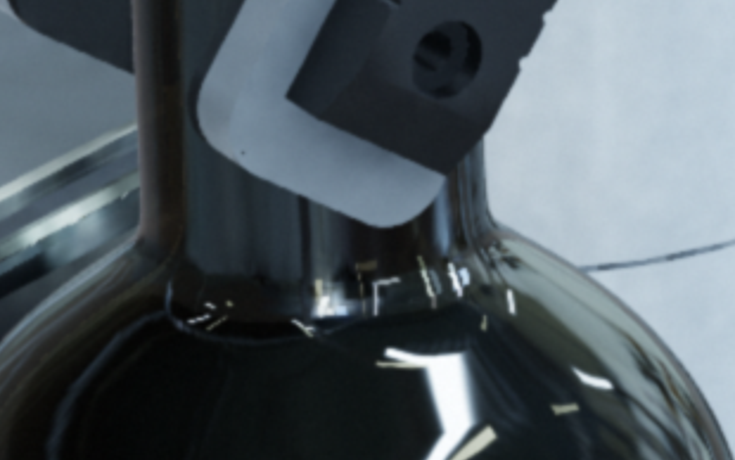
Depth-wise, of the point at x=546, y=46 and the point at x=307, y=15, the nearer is the point at x=307, y=15.
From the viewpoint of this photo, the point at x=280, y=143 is 19.1 in away.
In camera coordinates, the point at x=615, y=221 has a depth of 36.0 in.
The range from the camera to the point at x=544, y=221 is 35.9 in.
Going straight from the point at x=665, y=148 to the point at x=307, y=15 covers 17.0 in.
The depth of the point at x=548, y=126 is 35.7 in.
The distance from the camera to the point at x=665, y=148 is 35.9 in.
